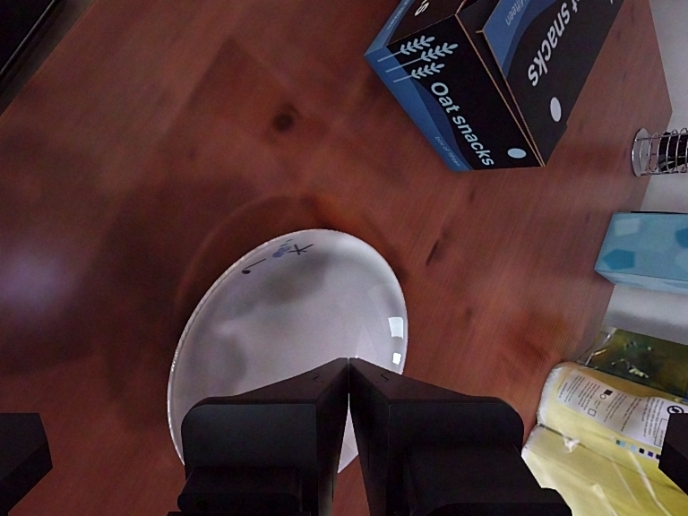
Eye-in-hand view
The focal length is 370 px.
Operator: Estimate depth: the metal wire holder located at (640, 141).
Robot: Its depth is about 66.4cm.
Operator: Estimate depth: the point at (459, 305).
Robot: Its depth is about 39.7cm.
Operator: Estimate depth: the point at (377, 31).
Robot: Its depth is about 28.8cm.
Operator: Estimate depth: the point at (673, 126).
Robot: Its depth is about 76.9cm.
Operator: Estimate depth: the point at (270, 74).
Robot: Its depth is about 24.0cm.
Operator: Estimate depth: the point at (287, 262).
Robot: Its depth is about 25.0cm.
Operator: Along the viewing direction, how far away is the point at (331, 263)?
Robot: The depth is 27.0cm.
